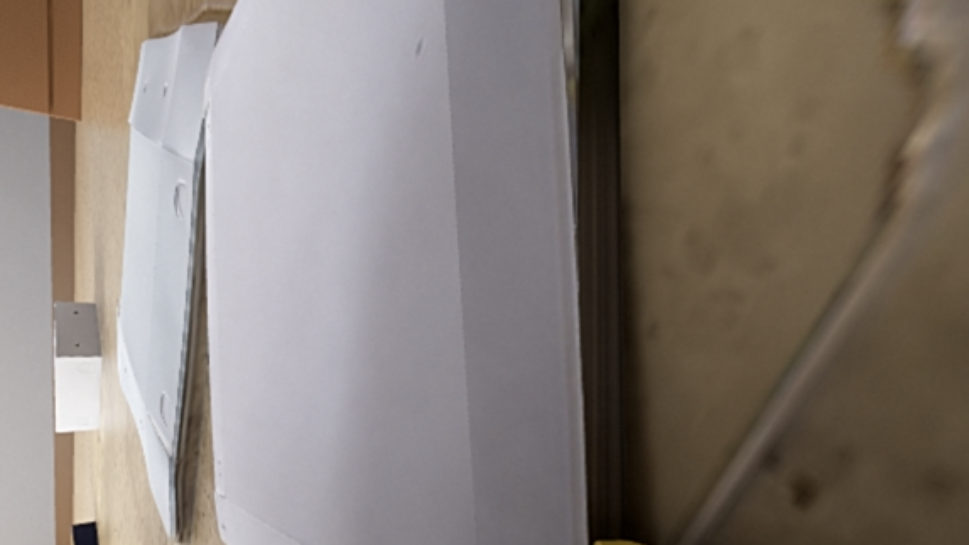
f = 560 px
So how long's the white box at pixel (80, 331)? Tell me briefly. Probably 279 mm.
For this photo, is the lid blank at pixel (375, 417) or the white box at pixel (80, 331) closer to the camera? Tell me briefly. Going with the lid blank.
